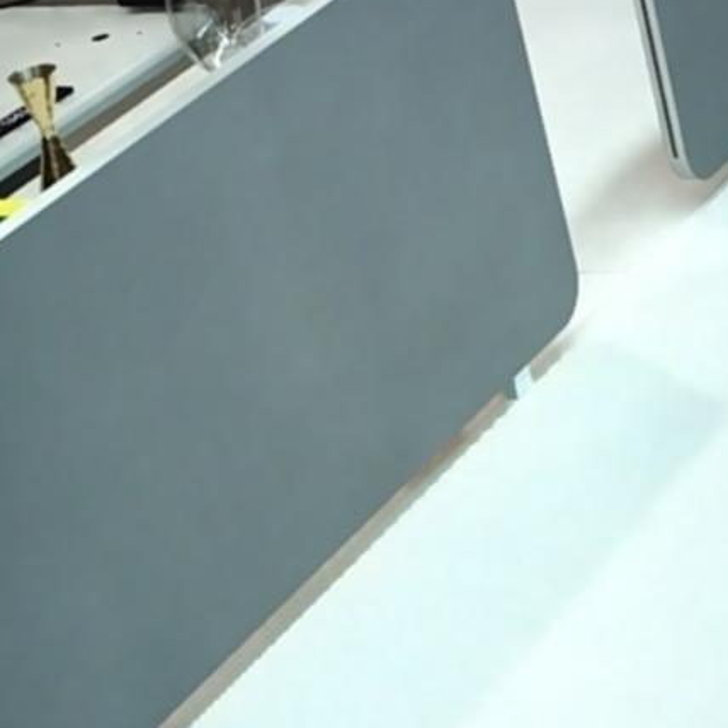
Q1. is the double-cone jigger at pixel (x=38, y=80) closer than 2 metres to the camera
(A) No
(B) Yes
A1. (A)

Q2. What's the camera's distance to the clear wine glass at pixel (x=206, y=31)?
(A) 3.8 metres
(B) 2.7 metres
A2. (B)

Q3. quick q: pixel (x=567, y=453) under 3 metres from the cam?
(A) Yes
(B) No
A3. (A)

